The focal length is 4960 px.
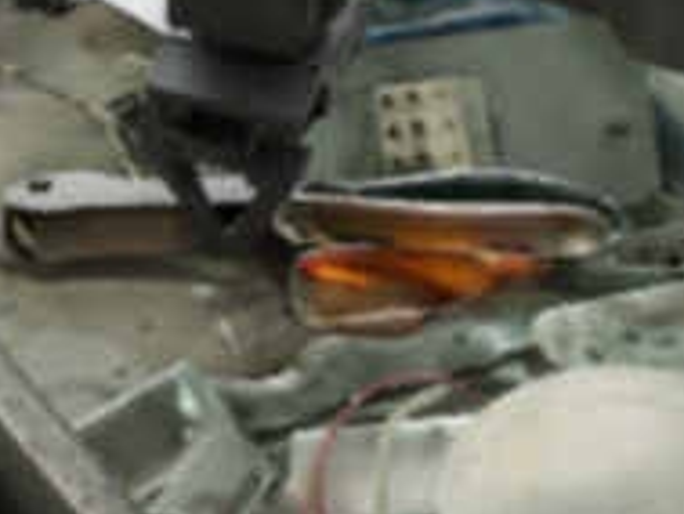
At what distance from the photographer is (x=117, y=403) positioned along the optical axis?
192.4 centimetres

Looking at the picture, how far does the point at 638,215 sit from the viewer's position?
202.8 cm

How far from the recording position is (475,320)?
1960 millimetres

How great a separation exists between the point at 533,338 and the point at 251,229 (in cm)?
12.3

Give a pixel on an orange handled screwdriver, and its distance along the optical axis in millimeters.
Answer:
[360,295], 1971 millimeters

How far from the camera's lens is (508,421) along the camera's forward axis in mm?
1835

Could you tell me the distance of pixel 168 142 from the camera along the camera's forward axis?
193.8 centimetres

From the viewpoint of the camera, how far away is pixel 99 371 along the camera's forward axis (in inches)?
78.62

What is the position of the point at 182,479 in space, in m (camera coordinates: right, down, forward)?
(-0.061, 0.085, 1.893)

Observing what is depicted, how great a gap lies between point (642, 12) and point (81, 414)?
348 millimetres

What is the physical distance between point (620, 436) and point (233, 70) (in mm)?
218

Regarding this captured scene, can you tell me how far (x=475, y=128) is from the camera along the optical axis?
80.91 inches

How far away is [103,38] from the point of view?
2.172 m

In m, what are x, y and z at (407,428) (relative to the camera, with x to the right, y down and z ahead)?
(0.025, 0.065, 1.888)

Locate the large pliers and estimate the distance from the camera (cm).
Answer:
(457, 197), 199.1 cm
